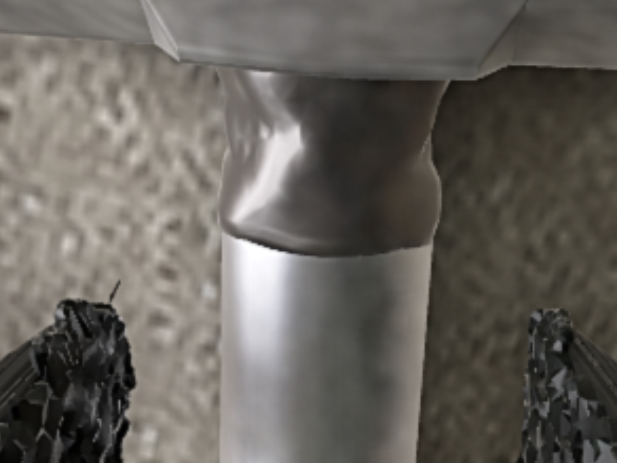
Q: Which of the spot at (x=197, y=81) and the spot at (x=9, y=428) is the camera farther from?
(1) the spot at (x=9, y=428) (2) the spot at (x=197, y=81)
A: 2
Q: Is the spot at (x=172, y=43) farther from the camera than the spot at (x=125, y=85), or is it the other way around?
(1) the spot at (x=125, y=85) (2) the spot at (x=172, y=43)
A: 1
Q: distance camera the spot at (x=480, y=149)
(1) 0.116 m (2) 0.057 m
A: 1
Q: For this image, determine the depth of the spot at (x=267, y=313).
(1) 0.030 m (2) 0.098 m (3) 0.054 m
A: 2
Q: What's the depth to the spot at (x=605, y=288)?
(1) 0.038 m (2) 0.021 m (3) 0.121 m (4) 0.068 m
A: 3
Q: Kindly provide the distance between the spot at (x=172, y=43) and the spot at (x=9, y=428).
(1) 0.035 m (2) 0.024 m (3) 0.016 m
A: 1
